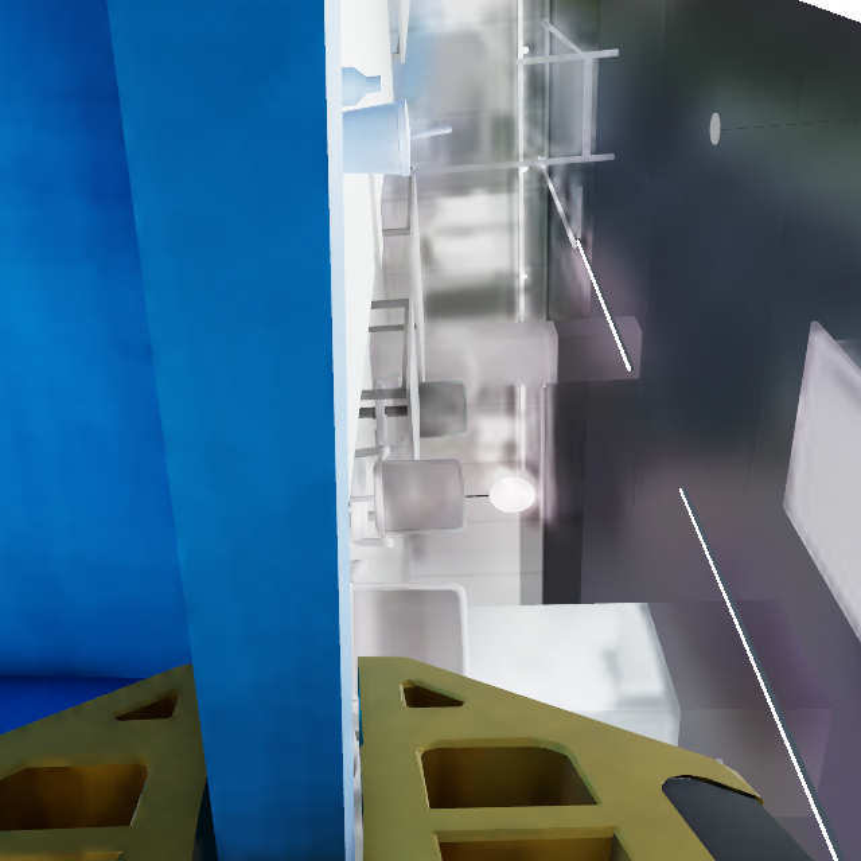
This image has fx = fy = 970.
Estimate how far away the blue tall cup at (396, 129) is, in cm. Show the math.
Physical span ≈ 8.2 cm
Edges: (396, 102), (398, 173)
Apparent span = √((398 − 396)² + (173 − 102)²) = 71 px
Distance = focal length × physical span ÷ apparent span = 970 × 8.2 ÷ 71 = 112.0 cm
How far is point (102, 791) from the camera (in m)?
0.072
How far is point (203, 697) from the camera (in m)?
0.040
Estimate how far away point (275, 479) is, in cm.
3.5
